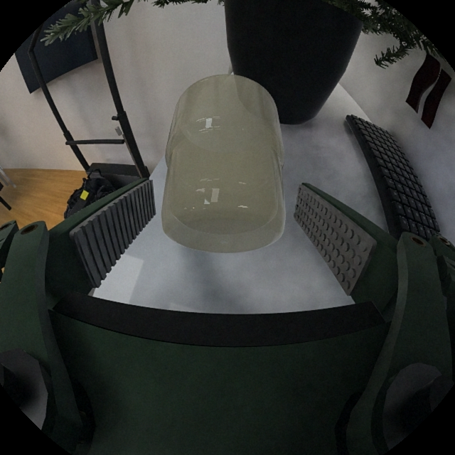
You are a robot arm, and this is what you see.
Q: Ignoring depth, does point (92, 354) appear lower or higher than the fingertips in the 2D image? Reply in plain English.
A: Point (92, 354) is lower in the 2D image.
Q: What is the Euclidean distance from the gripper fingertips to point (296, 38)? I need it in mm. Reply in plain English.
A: The gap from the gripper tips to point (296, 38) is around 167 mm.
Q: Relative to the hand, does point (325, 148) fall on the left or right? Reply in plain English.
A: The side of the gripper that point (325, 148) is on is the right.
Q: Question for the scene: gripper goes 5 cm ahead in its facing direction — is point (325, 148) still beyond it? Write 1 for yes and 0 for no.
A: 1
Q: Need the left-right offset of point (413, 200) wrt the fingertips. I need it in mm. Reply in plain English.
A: The left-right offset of point (413, 200) with respect to the end effector is 219 mm to the right.
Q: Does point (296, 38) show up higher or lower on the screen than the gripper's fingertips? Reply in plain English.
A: In the image, point (296, 38) appears higher than the gripper's fingertips.
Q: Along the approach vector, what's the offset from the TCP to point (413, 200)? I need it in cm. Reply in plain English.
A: Depth-wise, along the approach, point (413, 200) lies in front of the fingers by 2.7 cm.
